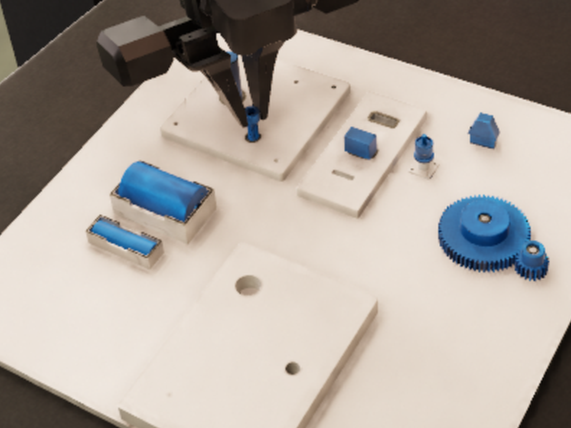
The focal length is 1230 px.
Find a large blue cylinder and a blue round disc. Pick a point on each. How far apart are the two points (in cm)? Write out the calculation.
Large blue cylinder: pixel (147, 182), depth ≈ 87.4 cm
Blue round disc: pixel (466, 232), depth ≈ 82.9 cm
Difference in the image plane ≈ 22.0 cm
Depth difference = 87.4 - 82.9 = 4.5 cm
Straight-line distance = sqrt(difference in the image plane^2 + depth difference^2) = sqrt(22.0^2 + 4.5^2) = 22.5 cm
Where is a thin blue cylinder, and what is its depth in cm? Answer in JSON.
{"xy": [110, 229], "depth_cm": 86.7}
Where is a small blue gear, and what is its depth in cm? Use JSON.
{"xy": [538, 264], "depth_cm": 80.8}
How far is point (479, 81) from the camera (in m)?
0.97
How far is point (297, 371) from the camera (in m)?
0.78
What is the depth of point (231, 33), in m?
0.81
